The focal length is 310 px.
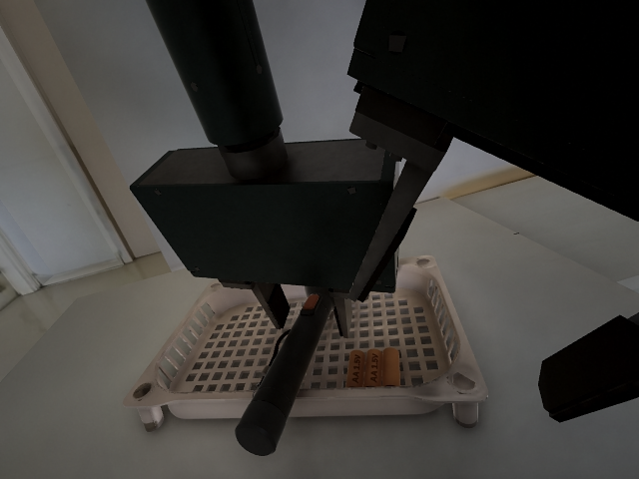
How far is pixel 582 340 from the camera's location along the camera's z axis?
0.122 metres

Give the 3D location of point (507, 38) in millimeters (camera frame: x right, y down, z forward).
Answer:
(37, -40, 61)

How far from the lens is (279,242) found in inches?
7.25

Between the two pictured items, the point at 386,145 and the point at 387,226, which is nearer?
the point at 386,145

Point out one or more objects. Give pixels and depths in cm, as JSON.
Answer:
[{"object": "white tray", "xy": [446, 381], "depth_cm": 21.3}, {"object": "black flashlight", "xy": [307, 326], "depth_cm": 26.5}, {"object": "orange battery", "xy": [393, 368], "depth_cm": 25.0}, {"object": "black cylinder", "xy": [251, 433], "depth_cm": 18.5}]

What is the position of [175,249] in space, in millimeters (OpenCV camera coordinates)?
(-100, 7, 215)

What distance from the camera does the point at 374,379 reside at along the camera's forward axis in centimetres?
24.5

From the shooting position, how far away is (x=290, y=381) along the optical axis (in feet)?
0.709

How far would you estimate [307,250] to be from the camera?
0.183 meters

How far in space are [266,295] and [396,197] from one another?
0.180m

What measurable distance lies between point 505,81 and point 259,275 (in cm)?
17.9

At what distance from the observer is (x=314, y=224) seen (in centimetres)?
16.6

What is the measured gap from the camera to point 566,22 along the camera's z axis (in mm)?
57

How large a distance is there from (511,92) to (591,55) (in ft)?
0.043

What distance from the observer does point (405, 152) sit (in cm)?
8.5

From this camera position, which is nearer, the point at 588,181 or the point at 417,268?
the point at 588,181

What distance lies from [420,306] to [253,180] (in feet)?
0.786

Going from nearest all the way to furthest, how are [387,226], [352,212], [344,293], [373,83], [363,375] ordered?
[373,83] → [387,226] → [352,212] → [344,293] → [363,375]
